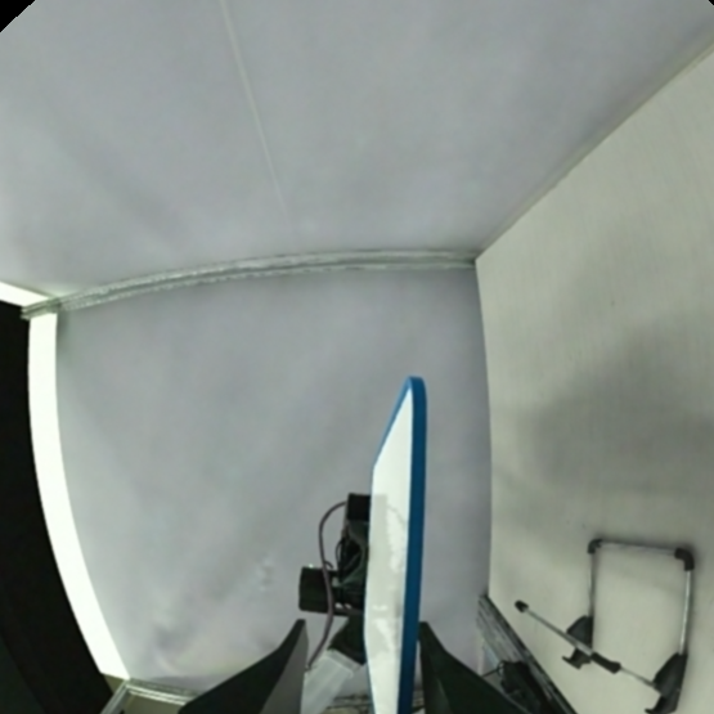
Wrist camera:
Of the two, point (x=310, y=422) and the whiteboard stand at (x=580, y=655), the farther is point (x=310, y=422).
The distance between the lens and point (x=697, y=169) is 16.2 centimetres.
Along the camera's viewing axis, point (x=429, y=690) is 8.9 centimetres out.
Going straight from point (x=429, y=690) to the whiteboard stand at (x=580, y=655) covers 36.5 centimetres.
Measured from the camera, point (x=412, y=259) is 69.4 centimetres away.
